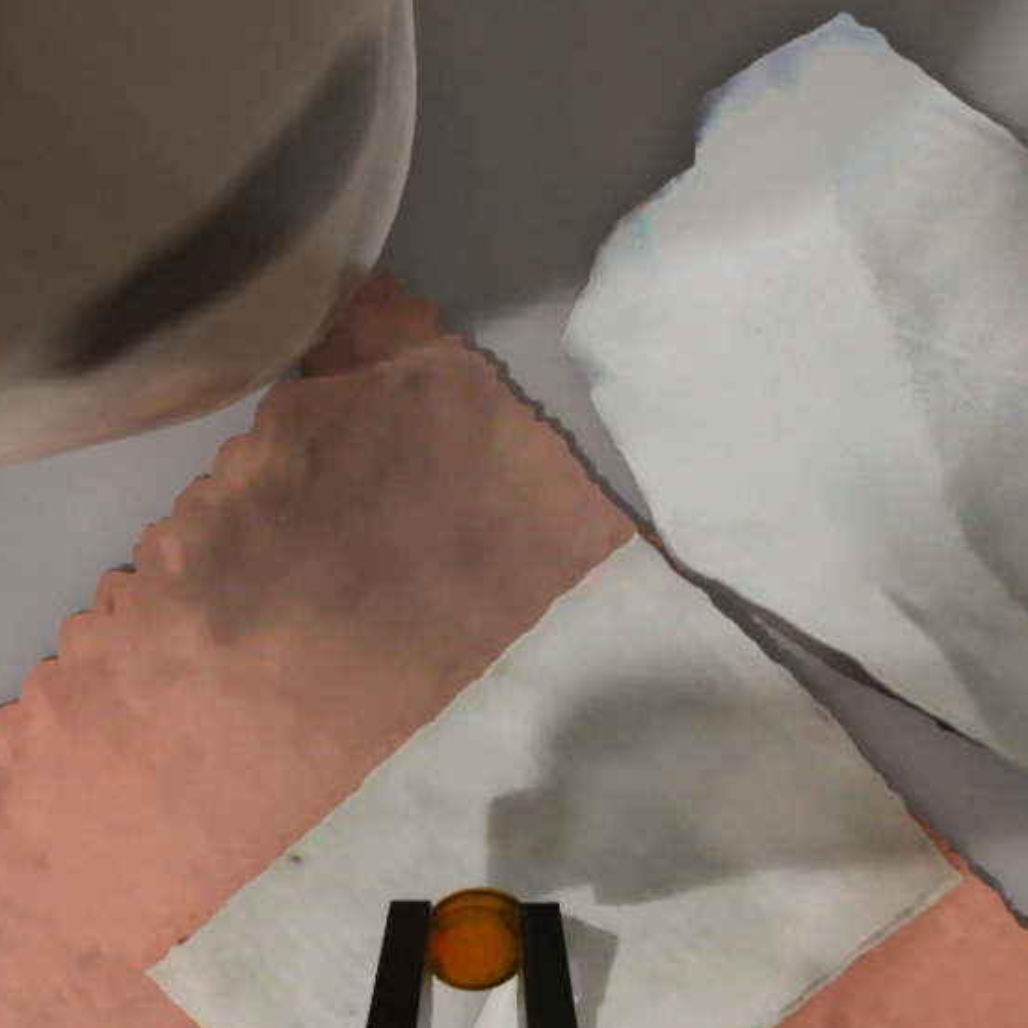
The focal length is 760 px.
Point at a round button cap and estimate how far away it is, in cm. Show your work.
Position in the image: (458, 926)
Endpoints: (475, 887), (475, 990)
Size in the image = 990 - 887 = 103 px
Actual size ~ 1.6 cm
Distance from the camera = focal length * actual size / size in the image = 760 * 1.6 / 103 = 11.8 cm
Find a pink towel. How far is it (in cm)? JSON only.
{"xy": [56, 883], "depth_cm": 14.7}
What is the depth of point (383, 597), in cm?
13.6
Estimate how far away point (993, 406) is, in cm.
11.2
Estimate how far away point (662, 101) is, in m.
0.12
